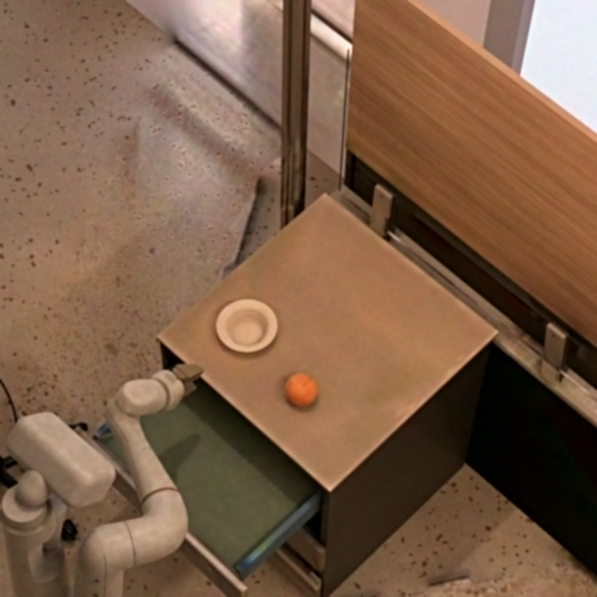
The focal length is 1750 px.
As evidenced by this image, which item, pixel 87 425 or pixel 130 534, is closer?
pixel 130 534

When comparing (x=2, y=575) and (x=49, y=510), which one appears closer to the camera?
(x=49, y=510)

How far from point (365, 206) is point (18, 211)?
1415 millimetres

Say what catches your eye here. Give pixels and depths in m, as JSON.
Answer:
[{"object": "orange fruit", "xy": [298, 393], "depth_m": 4.333}, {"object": "white bowl", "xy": [240, 328], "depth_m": 4.502}]

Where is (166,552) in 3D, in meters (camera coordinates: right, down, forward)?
(-0.291, 0.561, 3.856)

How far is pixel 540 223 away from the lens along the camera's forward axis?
4233 mm

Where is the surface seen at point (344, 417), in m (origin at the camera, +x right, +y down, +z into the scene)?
(0.115, 0.297, 4.380)

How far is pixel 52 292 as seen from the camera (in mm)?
5506

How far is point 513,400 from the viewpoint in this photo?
471.7 centimetres

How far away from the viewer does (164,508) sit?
12.721 ft

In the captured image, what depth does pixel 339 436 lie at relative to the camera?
4351 millimetres

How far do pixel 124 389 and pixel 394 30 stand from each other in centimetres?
106.3

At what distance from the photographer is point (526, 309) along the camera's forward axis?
4.609 meters

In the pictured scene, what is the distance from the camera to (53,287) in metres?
5.517

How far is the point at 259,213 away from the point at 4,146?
88.4cm

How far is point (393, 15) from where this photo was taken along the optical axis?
411.9 cm

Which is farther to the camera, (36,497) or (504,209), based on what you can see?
(504,209)

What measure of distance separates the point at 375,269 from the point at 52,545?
1.170 meters
